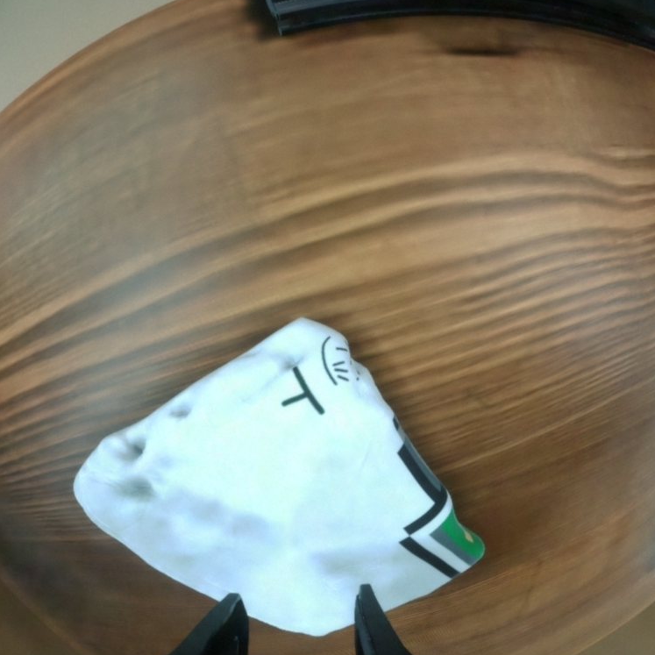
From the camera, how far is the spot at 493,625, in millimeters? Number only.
212

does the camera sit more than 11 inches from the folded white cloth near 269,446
No

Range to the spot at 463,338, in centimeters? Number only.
15.4

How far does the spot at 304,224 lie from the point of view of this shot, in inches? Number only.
5.5

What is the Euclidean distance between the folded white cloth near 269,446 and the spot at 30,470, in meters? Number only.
0.183

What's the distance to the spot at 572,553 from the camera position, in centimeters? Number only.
19.8

